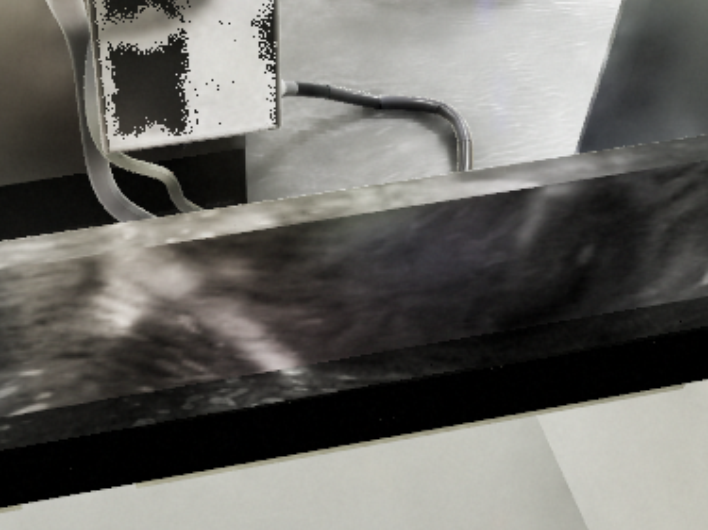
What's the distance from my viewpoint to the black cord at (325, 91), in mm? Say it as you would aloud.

Nine hundred eighty-one millimetres.

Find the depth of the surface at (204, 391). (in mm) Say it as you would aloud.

Eight hundred forty-three millimetres.

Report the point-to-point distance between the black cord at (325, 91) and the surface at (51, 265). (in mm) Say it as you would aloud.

Two hundred forty-nine millimetres.

